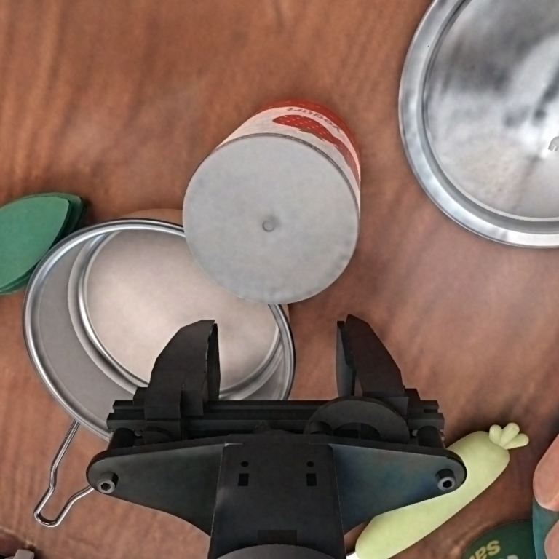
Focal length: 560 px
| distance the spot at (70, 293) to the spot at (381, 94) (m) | 0.139 |
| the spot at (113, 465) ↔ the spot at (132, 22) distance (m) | 0.135 |
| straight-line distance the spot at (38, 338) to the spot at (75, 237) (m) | 0.047 |
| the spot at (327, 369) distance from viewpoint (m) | 0.226 |
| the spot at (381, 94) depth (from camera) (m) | 0.179 |
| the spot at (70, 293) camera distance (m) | 0.222 |
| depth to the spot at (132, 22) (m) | 0.180 |
